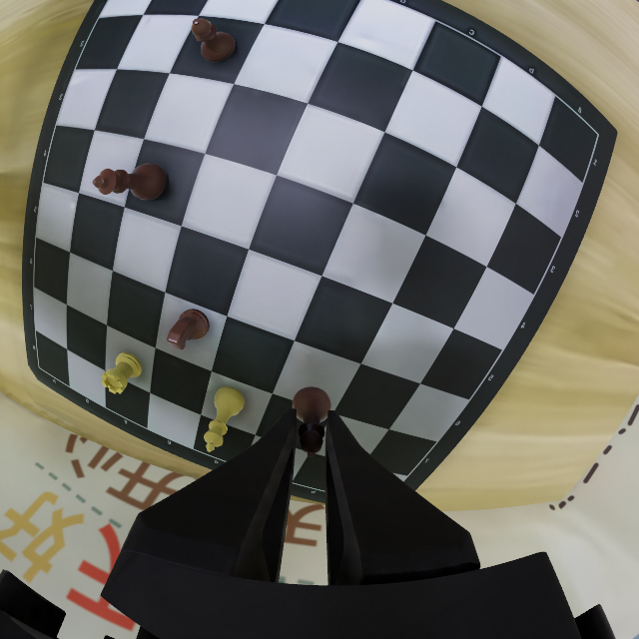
- Report the point-to-point distance between the surface at x=42, y=149 and the surface at x=202, y=342. Report lengths in centimetres.
- About 16.5 centimetres
- For this image, determine the depth of the surface at x=242, y=261. Report lengths in centimetres.
- About 14.3 centimetres
- camera to the surface at x=42, y=149 distance pls
Report lengths in centimetres.
- About 11.6 centimetres
- Quick sanity check: the surface at x=202, y=342 more than 10 centimetres out from the camera?
- Yes
- How far away does the surface at x=349, y=306 sit from the point where this was shot (centimetres)?
- About 15.0 centimetres
- Depth of the surface at x=565, y=464 from the viewer (centimetres)?
- About 22.7 centimetres
- How long would a straight line from the surface at x=349, y=306 to the surface at x=393, y=308 be (centimetres)?
- About 2.2 centimetres
- Distance of the surface at x=393, y=308 from the lens (centimetres)?
- About 14.9 centimetres
